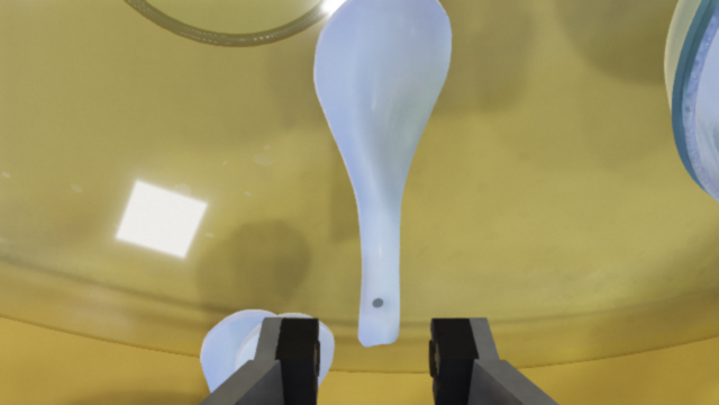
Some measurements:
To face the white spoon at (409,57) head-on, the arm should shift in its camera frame up.
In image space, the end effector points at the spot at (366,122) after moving up.
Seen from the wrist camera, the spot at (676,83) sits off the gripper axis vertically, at 2.4 inches up.
